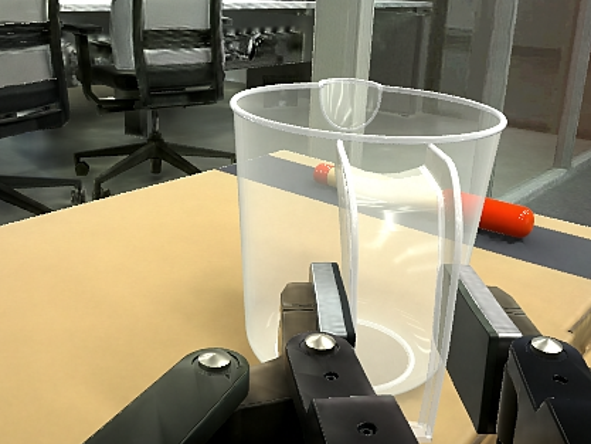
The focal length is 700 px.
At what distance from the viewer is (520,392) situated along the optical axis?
0.117 metres

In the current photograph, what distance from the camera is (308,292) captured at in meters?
0.155

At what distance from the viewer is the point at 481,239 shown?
356 millimetres

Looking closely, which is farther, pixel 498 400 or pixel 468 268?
pixel 468 268

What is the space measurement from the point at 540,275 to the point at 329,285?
0.640ft

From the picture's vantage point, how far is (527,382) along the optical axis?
115mm

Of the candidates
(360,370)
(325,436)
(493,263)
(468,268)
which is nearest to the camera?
(325,436)

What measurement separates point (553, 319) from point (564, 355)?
0.160 m

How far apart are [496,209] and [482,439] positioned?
0.563 feet

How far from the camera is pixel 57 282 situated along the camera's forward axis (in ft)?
0.916

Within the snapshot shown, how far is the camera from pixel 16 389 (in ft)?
0.690

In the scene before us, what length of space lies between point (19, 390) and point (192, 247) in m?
0.124

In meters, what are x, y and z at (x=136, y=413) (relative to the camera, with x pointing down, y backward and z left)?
(0.028, -0.103, 0.023)

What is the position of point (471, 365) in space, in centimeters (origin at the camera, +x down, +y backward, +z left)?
(2.9, -14.3, -3.5)

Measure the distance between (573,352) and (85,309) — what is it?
0.185 meters

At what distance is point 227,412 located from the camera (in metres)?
0.110

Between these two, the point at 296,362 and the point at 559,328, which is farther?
the point at 559,328

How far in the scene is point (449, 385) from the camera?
0.229 m

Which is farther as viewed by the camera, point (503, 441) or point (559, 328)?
point (559, 328)

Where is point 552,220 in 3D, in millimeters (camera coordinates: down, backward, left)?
(-1, -386, -140)

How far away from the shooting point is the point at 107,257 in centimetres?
30.6

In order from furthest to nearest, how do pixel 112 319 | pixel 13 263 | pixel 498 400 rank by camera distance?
1. pixel 13 263
2. pixel 112 319
3. pixel 498 400

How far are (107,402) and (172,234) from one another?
5.36 inches
